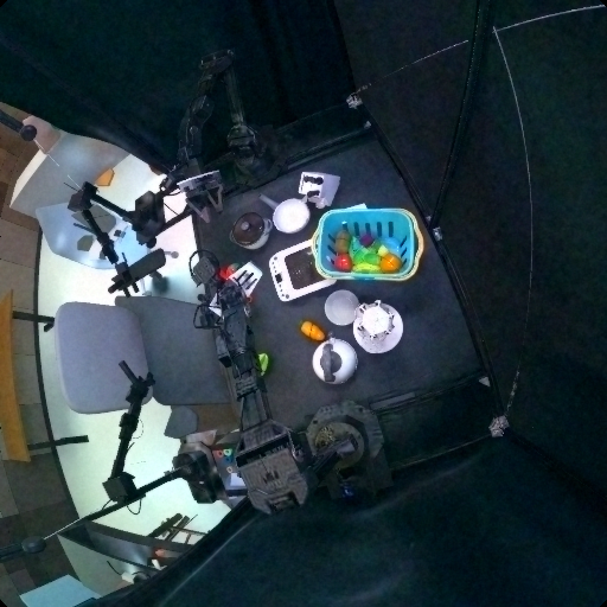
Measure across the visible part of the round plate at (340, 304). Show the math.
True size: about 10.0 cm
Edges: (342, 290), (342, 326)
Size in pixels = 326 - 290 = 36 px
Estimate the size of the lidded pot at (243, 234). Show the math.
True size: about 11.5 cm
Edges: (236, 242), (261, 216)
Size in pixels = sqrt((261 - 236)^2 + (242 - 216)^2) = 36 px
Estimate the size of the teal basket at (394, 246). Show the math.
True size: about 28.7 cm
Edges: (312, 244), (423, 244)
Size in pixels = 423 - 312 = 111 px
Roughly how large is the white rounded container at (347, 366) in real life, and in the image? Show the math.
True size: about 11.8 cm
Edges: (321, 379), (348, 343)
Size in pixels = sqrt((348 - 321)^2 + (379 - 343)^2) = 45 px
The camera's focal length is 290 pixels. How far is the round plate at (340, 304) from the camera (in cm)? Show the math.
Depth = focal length * true size / size in pixels = 290 * 10.0 / 36 = 80.6 cm
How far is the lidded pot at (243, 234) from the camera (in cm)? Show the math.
Depth = focal length * true size / size in pixels = 290 * 11.5 / 36 = 92.6 cm
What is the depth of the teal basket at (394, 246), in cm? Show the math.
Depth = focal length * true size / size in pixels = 290 * 28.7 / 111 = 75.0 cm
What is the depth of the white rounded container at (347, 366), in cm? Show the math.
Depth = focal length * true size / size in pixels = 290 * 11.8 / 45 = 76.0 cm
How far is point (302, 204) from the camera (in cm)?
89.5
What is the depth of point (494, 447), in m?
0.563
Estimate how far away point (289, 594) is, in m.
0.318
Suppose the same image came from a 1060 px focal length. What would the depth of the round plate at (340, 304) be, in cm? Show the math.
Depth = focal length * true size / size in pixels = 1060 * 10.0 / 36 = 294.4 cm
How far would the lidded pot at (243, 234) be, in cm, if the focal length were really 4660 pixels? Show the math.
Depth = focal length * true size / size in pixels = 4660 * 11.5 / 36 = 1488.6 cm
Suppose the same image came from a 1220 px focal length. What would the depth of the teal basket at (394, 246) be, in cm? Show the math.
Depth = focal length * true size / size in pixels = 1220 * 28.7 / 111 = 315.4 cm
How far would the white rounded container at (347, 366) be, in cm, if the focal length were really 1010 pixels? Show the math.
Depth = focal length * true size / size in pixels = 1010 * 11.8 / 45 = 264.8 cm
